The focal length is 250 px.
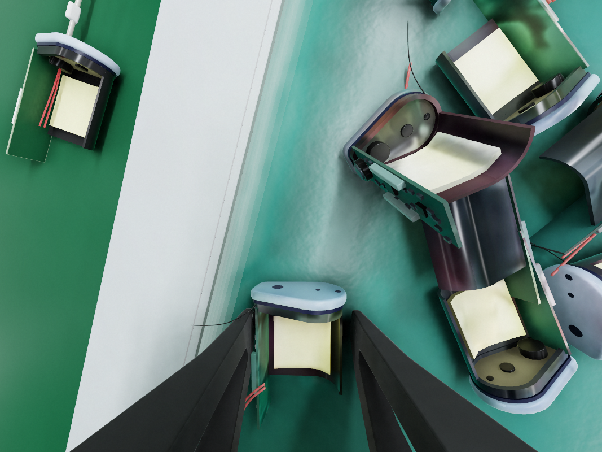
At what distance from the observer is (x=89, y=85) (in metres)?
0.111

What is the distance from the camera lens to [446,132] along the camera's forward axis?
0.290ft

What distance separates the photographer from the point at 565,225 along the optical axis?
9.9cm

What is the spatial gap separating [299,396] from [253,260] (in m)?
0.063

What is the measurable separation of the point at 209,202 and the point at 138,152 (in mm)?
37

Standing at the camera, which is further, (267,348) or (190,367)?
(267,348)

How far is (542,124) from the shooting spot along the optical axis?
8.2 cm

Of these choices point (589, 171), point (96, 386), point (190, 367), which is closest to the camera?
point (190, 367)

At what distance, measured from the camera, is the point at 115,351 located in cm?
10.6

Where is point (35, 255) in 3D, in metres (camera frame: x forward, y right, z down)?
(0.119, -0.138, 0.015)

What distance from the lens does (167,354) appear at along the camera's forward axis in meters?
0.106

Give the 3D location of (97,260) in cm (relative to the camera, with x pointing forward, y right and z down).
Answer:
(11.9, -10.4, 1.8)

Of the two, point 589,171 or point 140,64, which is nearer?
point 589,171

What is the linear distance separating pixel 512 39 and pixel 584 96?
34 millimetres

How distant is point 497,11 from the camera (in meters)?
0.096

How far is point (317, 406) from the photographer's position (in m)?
0.108

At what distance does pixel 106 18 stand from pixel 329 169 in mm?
130
